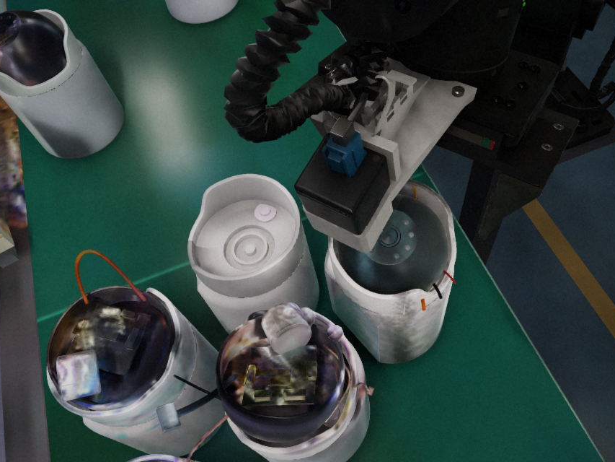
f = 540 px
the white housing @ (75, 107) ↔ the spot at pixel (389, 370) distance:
38 centimetres.
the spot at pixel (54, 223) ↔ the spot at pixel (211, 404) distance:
27 centimetres.
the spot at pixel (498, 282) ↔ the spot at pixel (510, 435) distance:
90 centimetres.
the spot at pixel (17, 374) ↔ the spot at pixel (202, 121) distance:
30 centimetres.
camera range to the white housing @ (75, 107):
53 centimetres.
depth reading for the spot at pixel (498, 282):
124 centimetres.
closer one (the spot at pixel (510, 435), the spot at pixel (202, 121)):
The spot at pixel (510, 435).
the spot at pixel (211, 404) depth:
39 centimetres.
